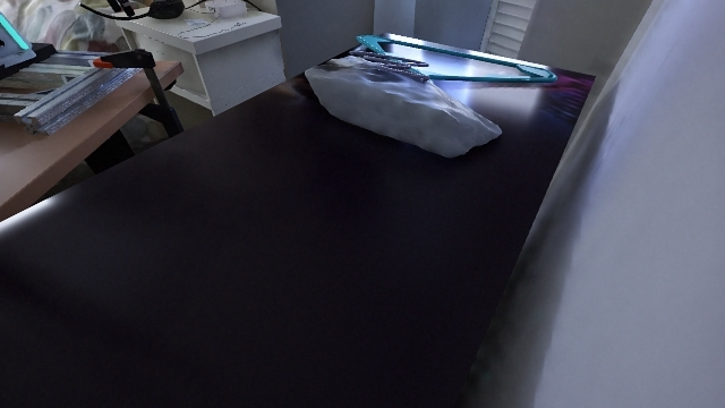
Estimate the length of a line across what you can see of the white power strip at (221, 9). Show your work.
Real size: about 12.9 cm
Edges: (207, 9), (246, 9)
Apparent size = 246 - 207 = 39 px
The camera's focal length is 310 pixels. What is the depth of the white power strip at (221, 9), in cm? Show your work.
Depth = focal length * real size / apparent size = 310 * 12.9 / 39 = 102.5 cm
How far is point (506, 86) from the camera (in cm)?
50.7
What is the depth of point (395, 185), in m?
0.340
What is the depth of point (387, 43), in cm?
64.6
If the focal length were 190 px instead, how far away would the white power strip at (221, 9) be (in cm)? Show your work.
Depth = focal length * real size / apparent size = 190 * 12.9 / 39 = 62.8 cm
